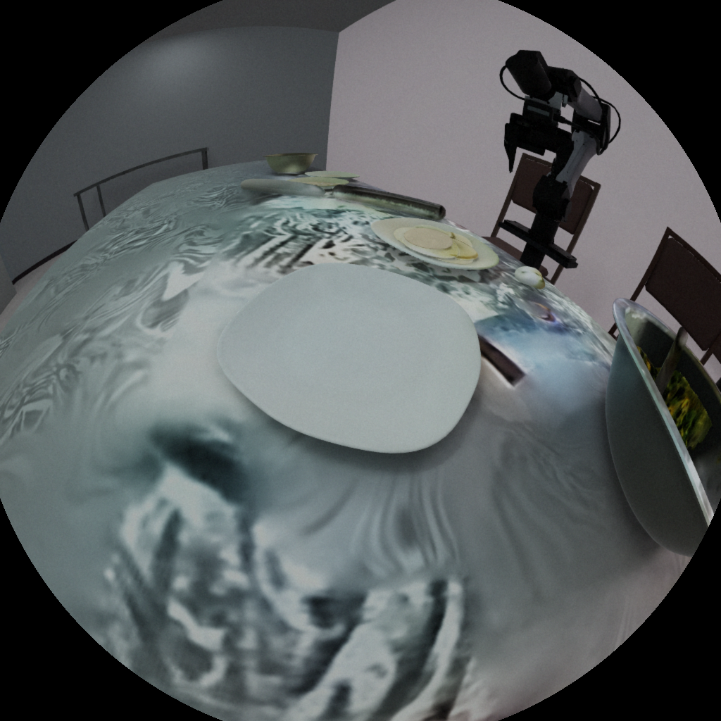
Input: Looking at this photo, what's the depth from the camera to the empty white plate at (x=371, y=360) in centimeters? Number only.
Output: 18.8
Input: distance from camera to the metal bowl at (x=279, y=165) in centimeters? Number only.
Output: 85.7
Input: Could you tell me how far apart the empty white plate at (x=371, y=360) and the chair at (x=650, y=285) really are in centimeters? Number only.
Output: 114.4
